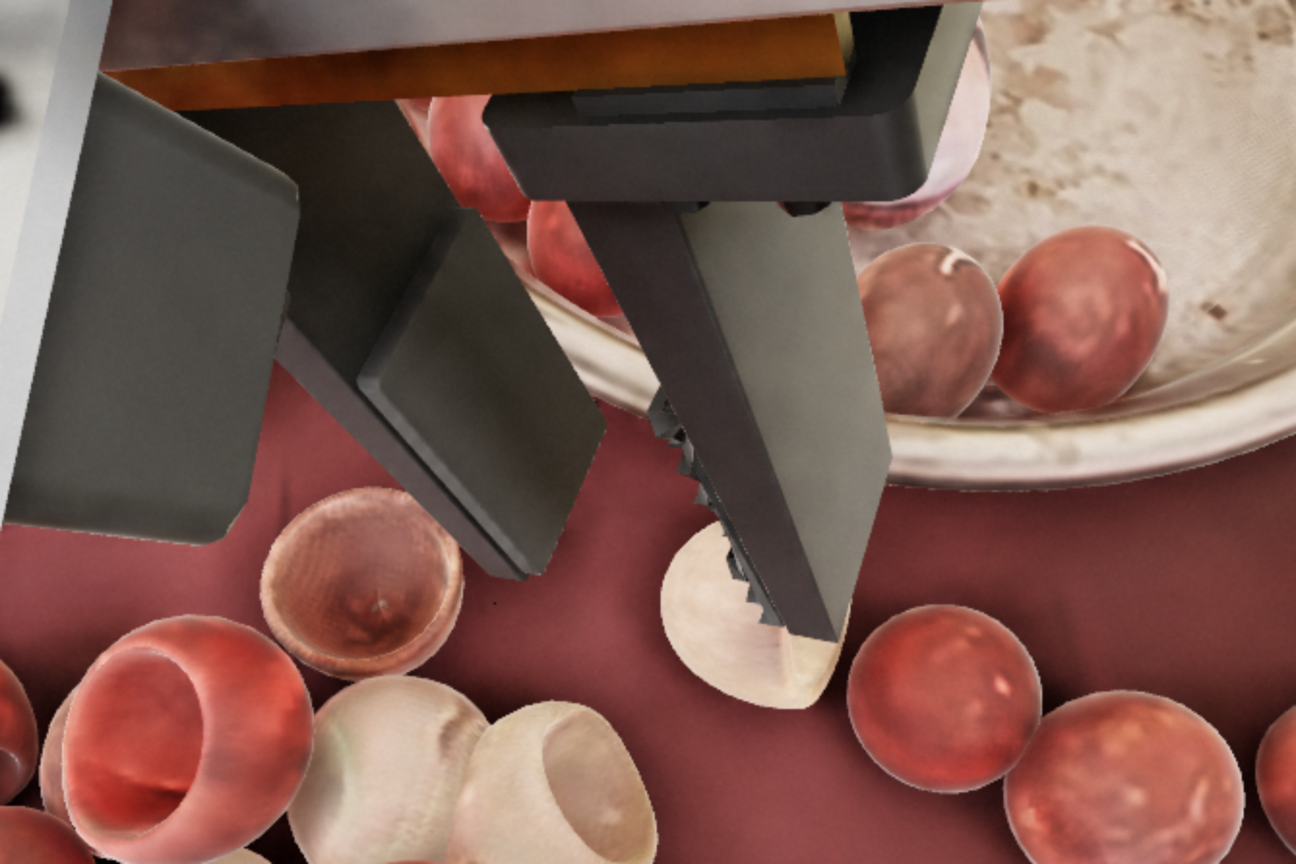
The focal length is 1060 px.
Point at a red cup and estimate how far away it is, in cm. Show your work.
Position in the image: (204, 754)
Endpoints: (63, 741), (313, 741)
Span in the image = 313 - 63 = 250 px
Real span ≈ 3.2 cm
Distance = focal length × real span / span in the image = 1060 × 3.2 / 250 = 13.6 cm
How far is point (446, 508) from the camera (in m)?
0.138
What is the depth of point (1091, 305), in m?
0.182
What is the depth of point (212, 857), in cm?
13.5
